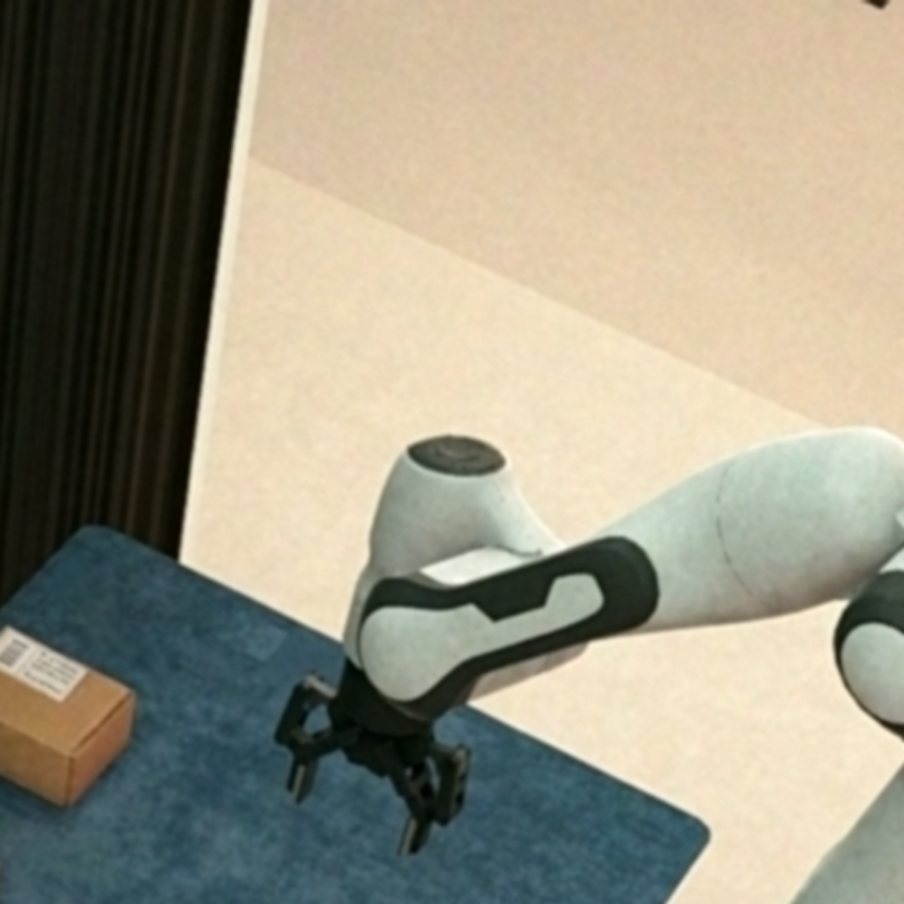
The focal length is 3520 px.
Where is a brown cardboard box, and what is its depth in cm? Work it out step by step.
Position in the image: (18, 714)
Edge pixels: (5, 776), (66, 658)
Apparent size = √((66 - 5)² + (776 - 658)²) = 133 px
Actual size ≈ 10.7 cm
Depth = focal length × actual size / apparent size = 3520 × 10.7 / 133 = 283.2 cm
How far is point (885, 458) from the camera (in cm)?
217.3
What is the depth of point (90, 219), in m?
2.91
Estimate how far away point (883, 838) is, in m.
2.26
